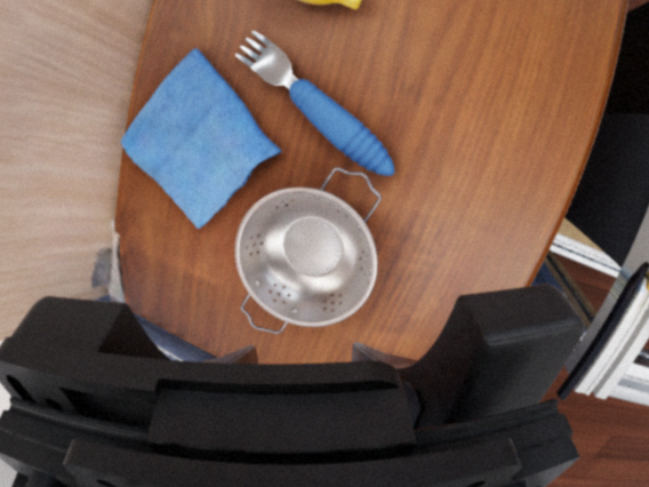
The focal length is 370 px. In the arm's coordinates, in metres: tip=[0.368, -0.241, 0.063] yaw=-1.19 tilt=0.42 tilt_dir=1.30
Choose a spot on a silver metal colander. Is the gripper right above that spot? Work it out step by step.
Silver metal colander: at (314, 253)
Going straight down, the gripper lands at: (354, 264)
Error right in the image ≈ -0.030 m
Error up in the image ≈ 0.004 m
Image right, in the arm's axes = (cos(yaw), sin(yaw)) = (cos(-1.19), sin(-1.19)) = (0.372, -0.928)
Image up, in the arm's axes = (-sin(yaw), cos(yaw)) = (0.928, 0.372)
Move = error right * image right + error up * image up = -0.030 * (0.372, -0.928) + 0.004 * (0.928, 0.372) = (-0.007, 0.029) m
Goal = tip + move = (0.368, -0.241) + (-0.007, 0.029) = (0.361, -0.212) m
Distance to move = sqrt((-0.007)^2 + 0.029^2) = 0.030 m
Lined up (within 0.02 m)? 0.030 >= 0.02, so no
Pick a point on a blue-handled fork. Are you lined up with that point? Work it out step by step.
Blue-handled fork: at (270, 64)
Going straight down, the gripper lands at: (354, 264)
Error right in the image ≈ -0.062 m
Error up in the image ≈ 0.140 m
Image right, in the arm's axes = (cos(yaw), sin(yaw)) = (cos(-1.19), sin(-1.19)) = (0.372, -0.928)
Image up, in the arm's axes = (-sin(yaw), cos(yaw)) = (0.928, 0.372)
Move = error right * image right + error up * image up = -0.062 * (0.372, -0.928) + 0.140 * (0.928, 0.372) = (0.107, 0.110) m
Goal = tip + move = (0.368, -0.241) + (0.107, 0.110) = (0.475, -0.131) m
Distance to move = sqrt(0.107^2 + 0.110^2) = 0.153 m
Lined up (within 0.02 m)? 0.153 >= 0.02, so no
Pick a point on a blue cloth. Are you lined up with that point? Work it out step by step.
Blue cloth: at (208, 118)
Going straight down, the gripper lands at: (354, 264)
Error right in the image ≈ -0.115 m
Error up in the image ≈ 0.104 m
Image right, in the arm's axes = (cos(yaw), sin(yaw)) = (cos(-1.19), sin(-1.19)) = (0.372, -0.928)
Image up, in the arm's axes = (-sin(yaw), cos(yaw)) = (0.928, 0.372)
Move = error right * image right + error up * image up = -0.115 * (0.372, -0.928) + 0.104 * (0.928, 0.372) = (0.054, 0.145) m
Goal = tip + move = (0.368, -0.241) + (0.054, 0.145) = (0.422, -0.096) m
Distance to move = sqrt(0.054^2 + 0.145^2) = 0.155 m
Lined up (within 0.02 m)? 0.155 >= 0.02, so no
